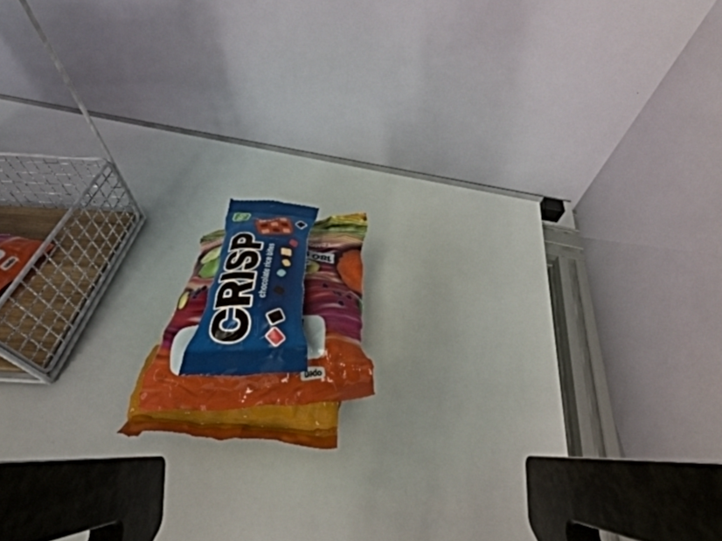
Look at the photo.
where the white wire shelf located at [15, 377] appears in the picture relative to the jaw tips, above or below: above
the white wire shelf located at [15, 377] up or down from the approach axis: down
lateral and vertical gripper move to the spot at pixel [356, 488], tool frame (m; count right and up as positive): (0.006, -0.091)
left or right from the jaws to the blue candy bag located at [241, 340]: left
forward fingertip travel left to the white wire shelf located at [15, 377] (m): 0.212
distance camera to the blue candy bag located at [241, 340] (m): 0.183
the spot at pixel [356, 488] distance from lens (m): 0.250
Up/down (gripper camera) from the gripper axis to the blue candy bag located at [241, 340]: up
